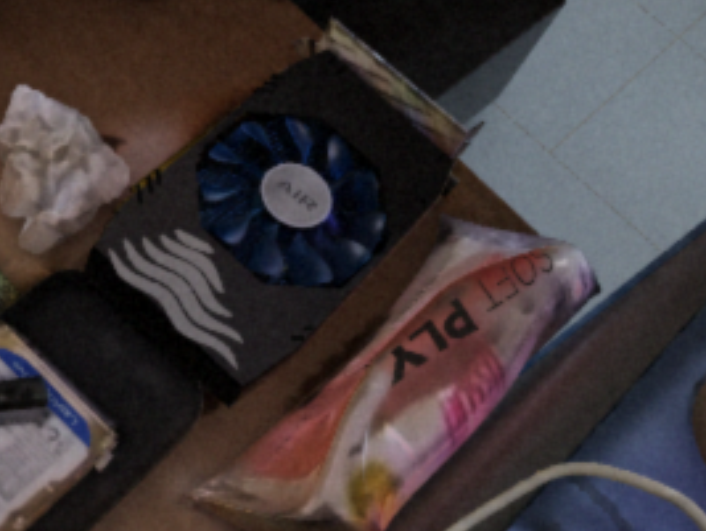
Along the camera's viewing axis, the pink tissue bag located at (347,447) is 37 cm out.
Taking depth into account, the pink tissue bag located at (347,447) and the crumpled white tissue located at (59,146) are 22 cm apart.
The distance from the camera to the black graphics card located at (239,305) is 41 cm.
